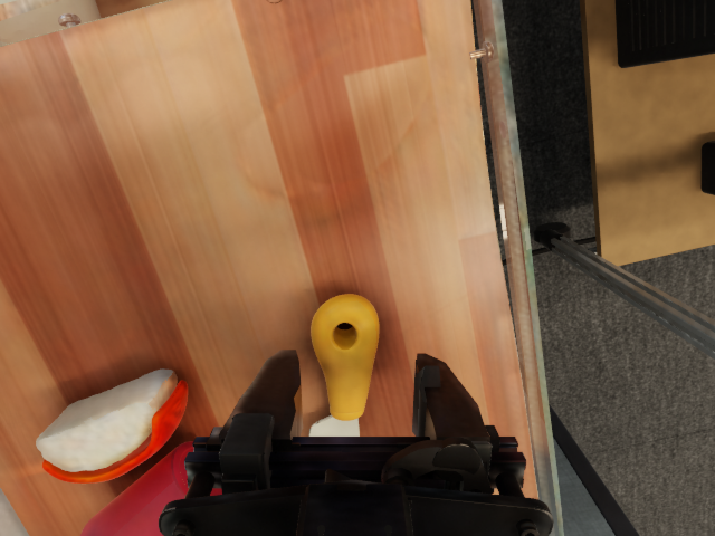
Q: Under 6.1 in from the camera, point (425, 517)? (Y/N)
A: Y.
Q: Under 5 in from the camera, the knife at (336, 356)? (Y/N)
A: N.
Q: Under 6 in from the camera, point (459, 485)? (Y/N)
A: Y.
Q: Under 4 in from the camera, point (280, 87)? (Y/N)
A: N.
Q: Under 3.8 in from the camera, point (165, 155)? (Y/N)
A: N.
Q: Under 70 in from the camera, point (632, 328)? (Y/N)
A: Y.
